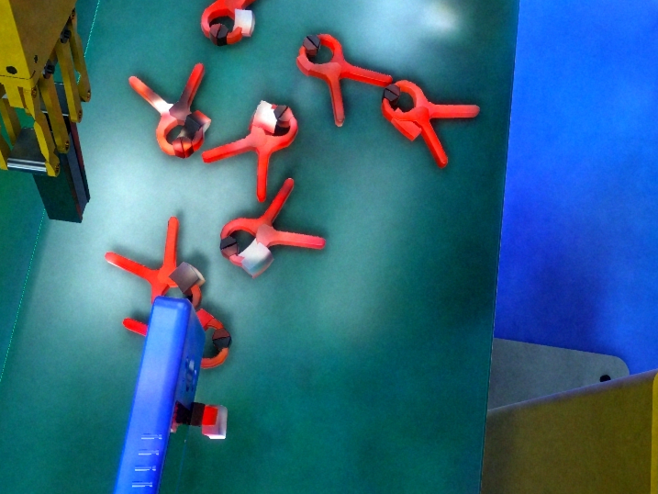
the depth at the red clamp at column 264, row 238?
Answer: about 26.9 in
Depth of the spot at pixel column 177, row 196 from the viewer?
Answer: about 27.6 in
Any idea how far the red clamp at column 264, row 238 is from the spot at pixel column 2, row 285?
Answer: about 9.1 in
Which object has the greater depth, the spot at pixel column 529, row 178 or the spot at pixel column 358, row 356?
Answer: the spot at pixel column 529, row 178
